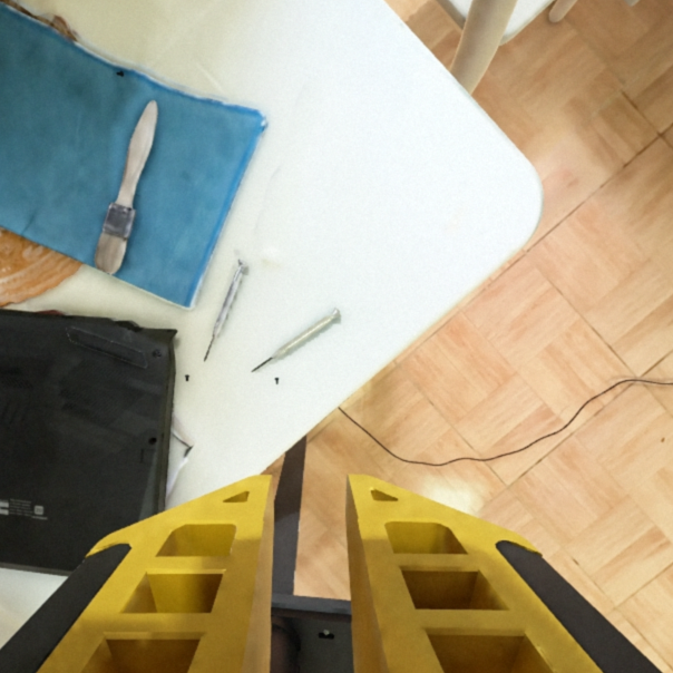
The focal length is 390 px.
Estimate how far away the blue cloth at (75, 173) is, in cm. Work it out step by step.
Actual span ~ 18.5 cm
Opposite edges: (45, 247), (122, 64)
Span in the image = sqrt((122 - 45)**2 + (247 - 64)**2) = 199 px
Distance from the camera = focal length * actual span / span in the image = 390 * 18.5 / 199 = 36.3 cm
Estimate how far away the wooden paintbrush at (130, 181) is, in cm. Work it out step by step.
Actual span ~ 16.3 cm
Opposite edges: (104, 271), (155, 101)
Span in the image = sqrt((155 - 104)**2 + (271 - 101)**2) = 177 px
Distance from the camera = focal length * actual span / span in the image = 390 * 16.3 / 177 = 35.9 cm
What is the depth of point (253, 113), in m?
0.360
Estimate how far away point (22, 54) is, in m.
0.366
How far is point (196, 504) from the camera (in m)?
0.072
